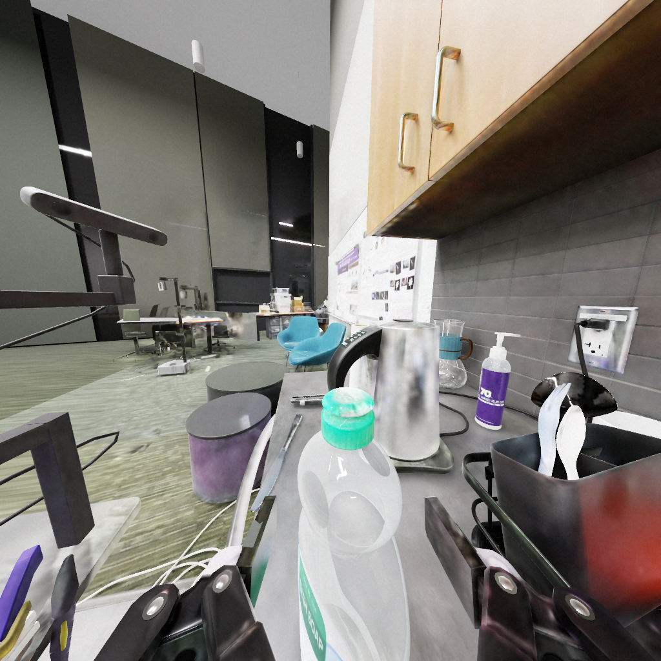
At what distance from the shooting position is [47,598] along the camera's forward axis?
263 millimetres

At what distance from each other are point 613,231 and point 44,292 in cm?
93.5

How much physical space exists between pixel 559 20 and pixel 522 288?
0.43 meters

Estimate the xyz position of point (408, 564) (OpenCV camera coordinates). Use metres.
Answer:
(0.084, 0.251, 0.209)

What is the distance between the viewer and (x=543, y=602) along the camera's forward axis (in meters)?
0.07

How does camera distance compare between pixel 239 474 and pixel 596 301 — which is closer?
pixel 596 301

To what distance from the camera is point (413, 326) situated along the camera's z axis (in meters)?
0.32

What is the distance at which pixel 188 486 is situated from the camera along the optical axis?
1.20m

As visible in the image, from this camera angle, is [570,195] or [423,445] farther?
[570,195]

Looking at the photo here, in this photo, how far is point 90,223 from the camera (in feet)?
1.10

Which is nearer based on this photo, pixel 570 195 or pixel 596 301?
pixel 596 301

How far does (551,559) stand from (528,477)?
52mm

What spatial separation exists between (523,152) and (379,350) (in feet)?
1.25

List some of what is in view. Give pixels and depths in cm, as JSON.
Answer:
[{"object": "silver electric kettle", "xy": [413, 401], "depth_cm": 30.9}, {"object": "purple pump bottle", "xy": [487, 405], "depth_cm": 42.2}]

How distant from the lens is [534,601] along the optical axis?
0.07 metres

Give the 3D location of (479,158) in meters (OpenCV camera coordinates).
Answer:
(0.244, -0.281, 0.317)

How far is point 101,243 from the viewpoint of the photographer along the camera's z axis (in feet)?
1.19

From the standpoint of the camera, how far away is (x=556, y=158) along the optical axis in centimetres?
31.6
